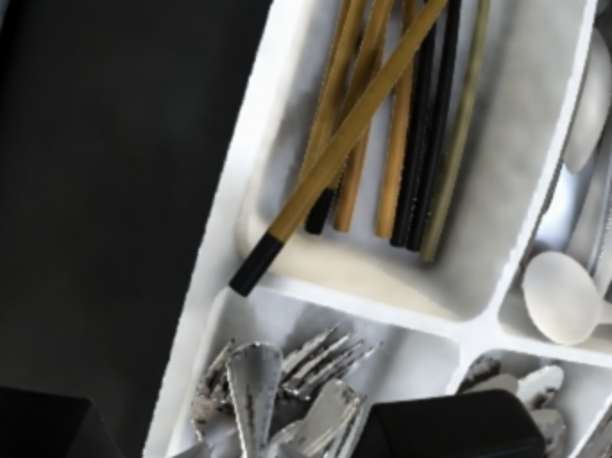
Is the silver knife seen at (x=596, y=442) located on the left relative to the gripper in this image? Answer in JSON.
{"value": false}
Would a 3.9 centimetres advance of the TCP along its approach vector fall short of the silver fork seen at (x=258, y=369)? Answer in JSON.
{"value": false}
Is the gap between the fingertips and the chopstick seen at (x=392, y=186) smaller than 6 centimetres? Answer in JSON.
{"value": false}
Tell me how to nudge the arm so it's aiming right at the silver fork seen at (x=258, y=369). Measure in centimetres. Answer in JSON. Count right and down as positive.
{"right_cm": 0.5, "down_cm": -2.5}
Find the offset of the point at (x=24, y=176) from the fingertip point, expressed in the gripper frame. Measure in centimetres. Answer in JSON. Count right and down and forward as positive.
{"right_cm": -9.2, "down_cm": -8.3, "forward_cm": 6.1}
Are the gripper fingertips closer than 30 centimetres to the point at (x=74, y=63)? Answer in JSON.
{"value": true}
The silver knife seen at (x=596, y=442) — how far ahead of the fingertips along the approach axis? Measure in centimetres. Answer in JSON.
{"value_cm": 2.0}
